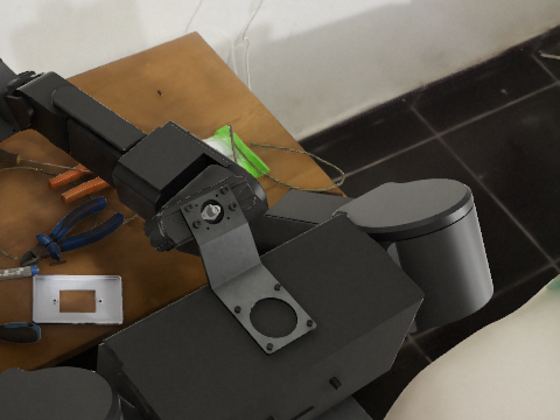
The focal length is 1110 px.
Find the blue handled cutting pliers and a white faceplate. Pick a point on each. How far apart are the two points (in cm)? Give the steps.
Blue handled cutting pliers: pixel (54, 242), depth ≈ 154.0 cm
White faceplate: pixel (105, 310), depth ≈ 149.8 cm
Difference across the image ≈ 12.0 cm
Depth difference = 154.0 − 149.8 = 4.2 cm
Total distance = √(difference across the image² + depth difference²) = √(12.0² + 4.2²) = 12.7 cm
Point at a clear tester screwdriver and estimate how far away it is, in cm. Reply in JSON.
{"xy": [5, 272], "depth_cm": 149.5}
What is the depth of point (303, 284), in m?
0.939
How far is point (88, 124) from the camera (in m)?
1.401
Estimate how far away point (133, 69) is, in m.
1.795
